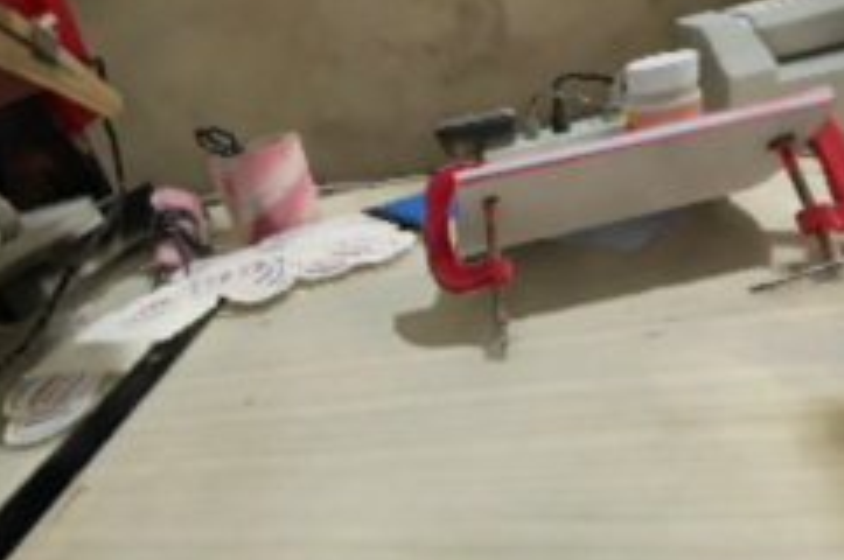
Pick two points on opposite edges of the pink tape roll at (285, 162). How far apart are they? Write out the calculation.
Actual span ≈ 11.3 cm
Edges: (217, 185), (304, 151)
Span in pixels = √((304 - 217)² + (185 - 151)²) = 93 px
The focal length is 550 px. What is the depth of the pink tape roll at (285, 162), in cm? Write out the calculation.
Distance = focal length × actual span / span in pixels = 550 × 11.3 / 93 = 66.8 cm
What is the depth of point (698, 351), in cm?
29.0
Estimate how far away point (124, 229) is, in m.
0.724
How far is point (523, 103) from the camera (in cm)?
83.5
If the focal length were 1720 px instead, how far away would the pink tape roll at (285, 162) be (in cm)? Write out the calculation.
Distance = focal length × actual span / span in pixels = 1720 × 11.3 / 93 = 209.0 cm
